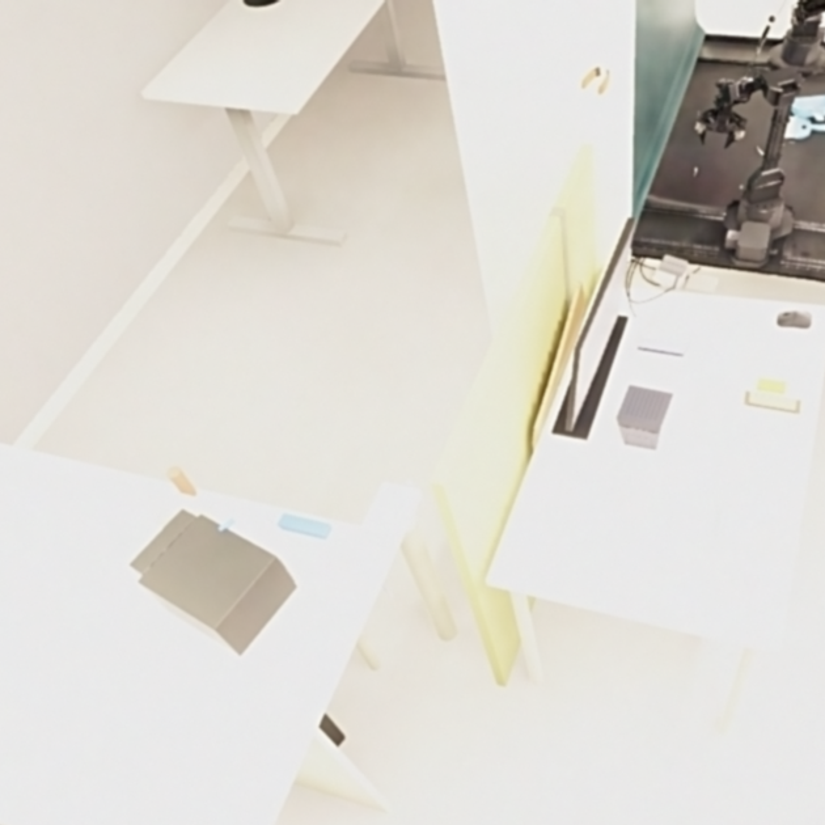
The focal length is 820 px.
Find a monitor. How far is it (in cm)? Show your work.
Pixel: (589, 351)
Endpoints: (566, 437), (631, 246)
Size in the image = √((631 − 566)² + (437 − 246)²) = 202 px
Actual size ≈ 52.7 cm
Depth = focal length × actual size ÷ size in the image = 820 × 52.7 ÷ 202 = 213.9 cm
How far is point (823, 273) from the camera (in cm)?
238.7
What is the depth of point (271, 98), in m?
3.186
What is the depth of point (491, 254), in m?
2.639
